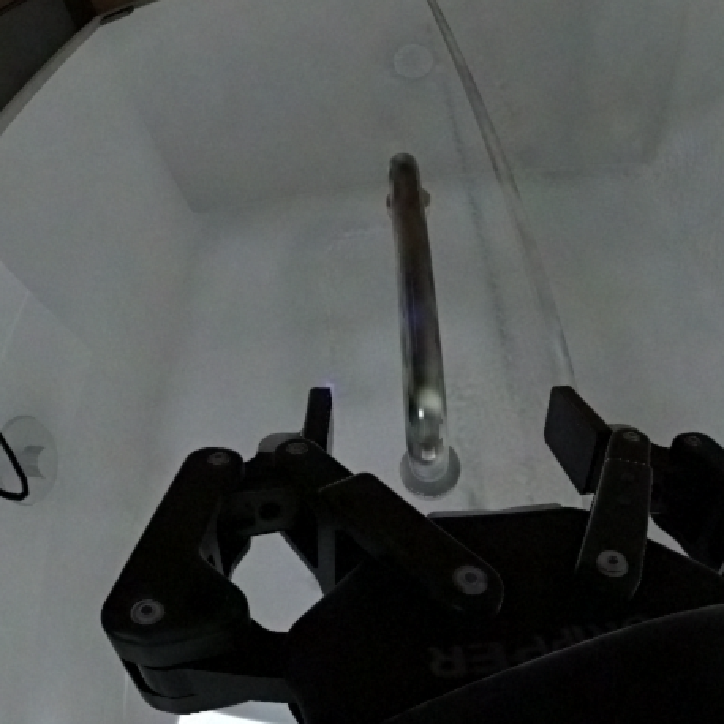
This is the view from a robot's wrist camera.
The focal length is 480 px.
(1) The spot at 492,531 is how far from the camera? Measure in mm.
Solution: It's 90 mm away.
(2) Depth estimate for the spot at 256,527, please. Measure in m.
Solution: Approximately 0.112 m.
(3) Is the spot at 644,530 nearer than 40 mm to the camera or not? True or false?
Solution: false
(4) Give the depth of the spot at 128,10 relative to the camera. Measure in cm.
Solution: Maybe 85.5 cm.
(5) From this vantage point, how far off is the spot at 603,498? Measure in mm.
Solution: Close to 88 mm.
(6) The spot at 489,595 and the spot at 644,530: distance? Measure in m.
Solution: Somewhere around 0.035 m.
